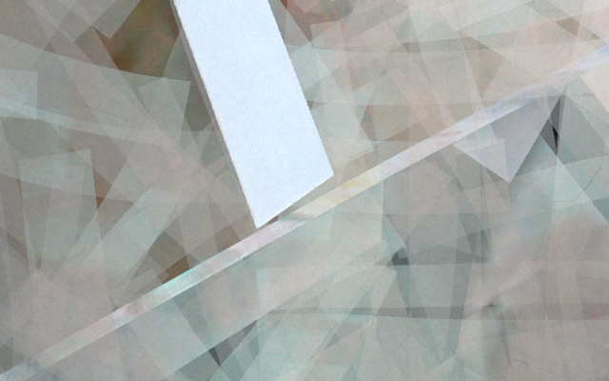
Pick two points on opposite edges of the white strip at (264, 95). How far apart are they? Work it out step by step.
Actual size ~ 3.2 cm
Opposite edges: (215, 114), (299, 83)
Size in the image = sqrt((299 - 215)**2 + (114 - 83)**2) = 90 px
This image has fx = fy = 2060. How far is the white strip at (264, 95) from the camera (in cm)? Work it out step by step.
Depth = focal length * actual size / size in the image = 2060 * 3.2 / 90 = 73.2 cm
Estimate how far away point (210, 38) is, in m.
0.736
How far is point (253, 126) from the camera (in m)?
0.723
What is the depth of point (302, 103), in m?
0.726
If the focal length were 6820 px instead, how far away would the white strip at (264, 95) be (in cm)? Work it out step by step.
Depth = focal length * actual size / size in the image = 6820 * 3.2 / 90 = 242.5 cm
